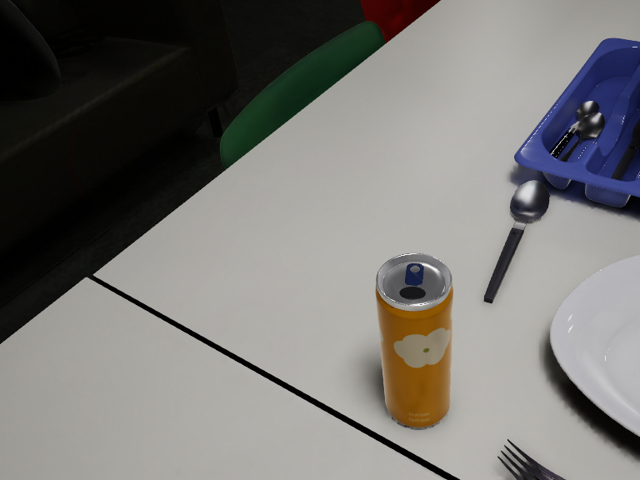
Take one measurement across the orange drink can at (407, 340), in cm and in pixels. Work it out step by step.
Actual size ~ 5.6 cm
Opposite edges: (380, 340), (452, 340)
Apparent size = 452 - 380 = 72 px
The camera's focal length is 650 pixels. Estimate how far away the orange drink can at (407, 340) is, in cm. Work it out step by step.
Depth = focal length * actual size / apparent size = 650 * 5.6 / 72 = 50.6 cm
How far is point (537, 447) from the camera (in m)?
0.534
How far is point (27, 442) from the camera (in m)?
0.598
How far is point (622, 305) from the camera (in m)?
0.610
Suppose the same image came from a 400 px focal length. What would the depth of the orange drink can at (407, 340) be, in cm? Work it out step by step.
Depth = focal length * actual size / apparent size = 400 * 5.6 / 72 = 31.1 cm
